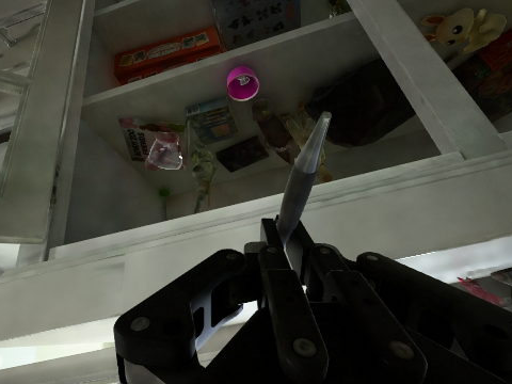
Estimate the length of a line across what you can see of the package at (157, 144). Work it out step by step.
Actual size ≈ 14.3 cm
Edge pixels: (125, 142), (188, 146)
Apparent size = sqrt((188 - 125)^2 + (146 - 142)^2) = 63 px
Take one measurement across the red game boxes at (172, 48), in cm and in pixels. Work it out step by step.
Actual size ≈ 27.6 cm
Edge pixels: (114, 69), (217, 33)
Apparent size = sqrt((217 - 114)^2 + (69 - 33)^2) = 109 px
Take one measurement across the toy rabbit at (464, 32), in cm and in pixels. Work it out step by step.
Actual size ≈ 7.5 cm
Edge pixels: (460, 9), (469, 53)
Apparent size = sqrt((469 - 460)^2 + (53 - 9)^2) = 45 px
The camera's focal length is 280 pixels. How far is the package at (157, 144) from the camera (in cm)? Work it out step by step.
Depth = focal length * actual size / apparent size = 280 * 14.3 / 63 = 63.6 cm
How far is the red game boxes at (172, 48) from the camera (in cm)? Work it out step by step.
Depth = focal length * actual size / apparent size = 280 * 27.6 / 109 = 70.9 cm
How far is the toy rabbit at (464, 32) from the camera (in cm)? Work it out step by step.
Depth = focal length * actual size / apparent size = 280 * 7.5 / 45 = 46.7 cm
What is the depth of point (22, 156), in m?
0.381
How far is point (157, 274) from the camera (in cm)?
28.6
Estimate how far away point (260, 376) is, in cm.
7.1
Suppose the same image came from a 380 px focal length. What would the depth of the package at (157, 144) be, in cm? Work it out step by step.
Depth = focal length * actual size / apparent size = 380 * 14.3 / 63 = 86.3 cm
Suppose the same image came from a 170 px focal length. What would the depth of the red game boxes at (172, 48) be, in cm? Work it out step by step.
Depth = focal length * actual size / apparent size = 170 * 27.6 / 109 = 43.0 cm
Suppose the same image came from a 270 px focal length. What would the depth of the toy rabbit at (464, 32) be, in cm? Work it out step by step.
Depth = focal length * actual size / apparent size = 270 * 7.5 / 45 = 45.0 cm
